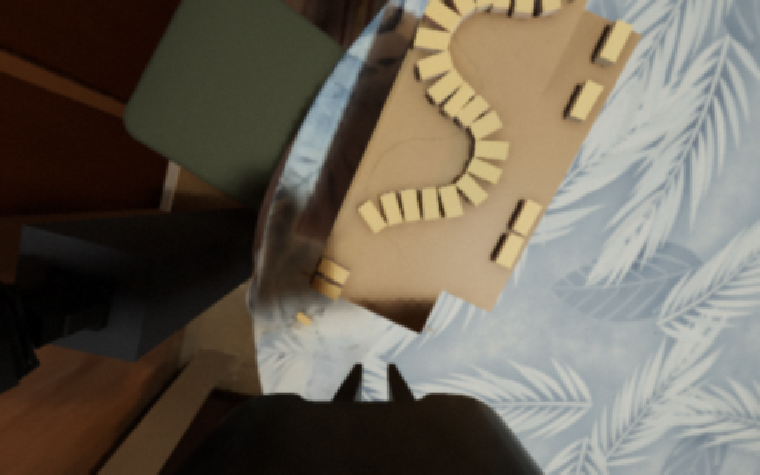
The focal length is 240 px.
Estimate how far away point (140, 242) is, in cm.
31.7
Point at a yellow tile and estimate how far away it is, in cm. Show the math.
Location: (429, 64)
Endpoints: (417, 71), (451, 60)
Size in pixels = sqrt((451 - 417)^2 + (71 - 60)^2) = 36 px
True size: about 2.0 cm
Distance from the camera = focal length * true size / size in pixels = 240 * 2.0 / 36 = 13.3 cm
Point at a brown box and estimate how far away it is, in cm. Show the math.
Location: (558, 51)
Endpoints: (384, 106), (552, 198)
Size in pixels = sqrt((552 - 384)^2 + (198 - 106)^2) = 192 px
True size: about 11.7 cm
Distance from the camera = focal length * true size / size in pixels = 240 * 11.7 / 192 = 14.6 cm
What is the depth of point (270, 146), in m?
0.55
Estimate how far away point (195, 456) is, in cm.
2.7
